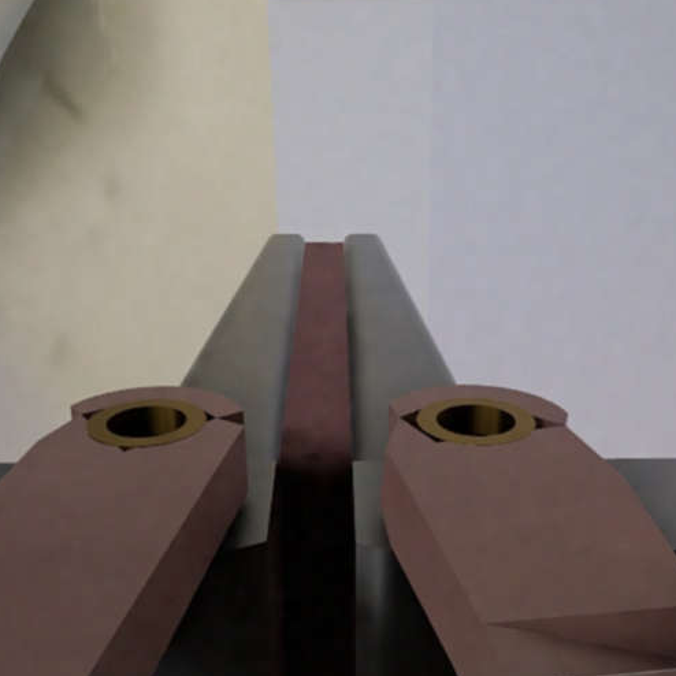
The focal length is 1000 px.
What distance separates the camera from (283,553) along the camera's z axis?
62 millimetres

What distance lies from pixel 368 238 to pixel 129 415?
0.062 metres

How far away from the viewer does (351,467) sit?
60mm

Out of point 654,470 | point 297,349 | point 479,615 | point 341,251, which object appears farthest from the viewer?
point 341,251

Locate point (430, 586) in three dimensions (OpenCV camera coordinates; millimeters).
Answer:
(4, 10, 41)

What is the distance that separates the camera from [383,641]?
0.161 ft

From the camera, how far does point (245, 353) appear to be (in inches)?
2.96

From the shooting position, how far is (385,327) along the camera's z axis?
0.081 m

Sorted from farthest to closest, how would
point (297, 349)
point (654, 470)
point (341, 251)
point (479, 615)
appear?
point (341, 251) > point (297, 349) > point (654, 470) > point (479, 615)

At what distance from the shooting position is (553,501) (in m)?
0.042

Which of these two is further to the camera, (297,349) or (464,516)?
(297,349)

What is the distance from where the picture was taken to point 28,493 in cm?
4.4

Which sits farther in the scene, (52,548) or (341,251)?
(341,251)

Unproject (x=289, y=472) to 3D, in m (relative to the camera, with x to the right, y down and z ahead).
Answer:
(-0.003, 0.008, 0.060)

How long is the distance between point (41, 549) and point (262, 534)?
1.3 cm

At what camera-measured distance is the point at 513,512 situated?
0.041 meters

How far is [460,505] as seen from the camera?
0.042 metres

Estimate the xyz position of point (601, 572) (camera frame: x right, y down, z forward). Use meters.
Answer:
(0.010, 0.009, 0.037)

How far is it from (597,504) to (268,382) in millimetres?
32

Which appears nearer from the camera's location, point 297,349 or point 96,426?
point 96,426

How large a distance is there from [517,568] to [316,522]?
2.6 cm

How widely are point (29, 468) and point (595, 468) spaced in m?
0.026
